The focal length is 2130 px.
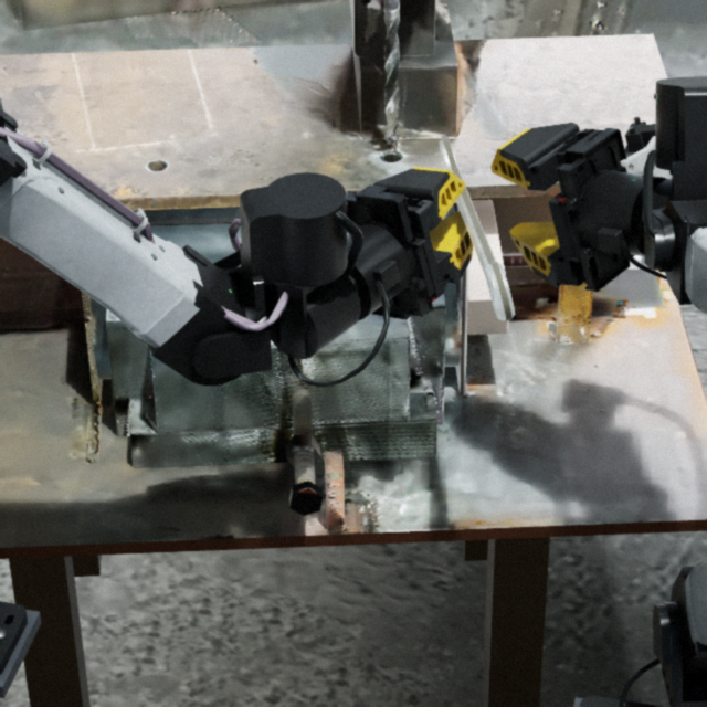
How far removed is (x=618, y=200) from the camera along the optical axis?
1.489m

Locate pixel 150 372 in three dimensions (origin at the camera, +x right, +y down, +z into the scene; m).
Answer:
(-0.166, 0.016, 1.743)

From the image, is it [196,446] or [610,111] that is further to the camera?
[610,111]

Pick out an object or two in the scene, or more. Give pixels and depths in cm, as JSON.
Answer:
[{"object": "dark drill stand", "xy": [414, 71], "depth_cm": 179.9}]

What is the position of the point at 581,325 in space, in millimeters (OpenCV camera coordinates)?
(200, -25, 1870)

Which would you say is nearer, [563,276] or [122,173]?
[563,276]

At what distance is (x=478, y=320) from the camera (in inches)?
69.65

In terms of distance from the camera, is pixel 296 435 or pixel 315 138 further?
pixel 315 138

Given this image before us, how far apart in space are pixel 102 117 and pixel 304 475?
43.1 cm

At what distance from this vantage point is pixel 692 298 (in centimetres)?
136.0

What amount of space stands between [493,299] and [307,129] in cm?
42.6

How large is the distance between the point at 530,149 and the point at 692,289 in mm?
220

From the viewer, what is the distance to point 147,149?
1.832 m

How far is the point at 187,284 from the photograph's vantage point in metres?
1.454

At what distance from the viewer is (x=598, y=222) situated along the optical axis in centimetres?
150.2

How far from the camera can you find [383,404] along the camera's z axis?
172.8 cm

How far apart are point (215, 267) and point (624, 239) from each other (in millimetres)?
290

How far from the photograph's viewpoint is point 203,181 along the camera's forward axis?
70.49 inches
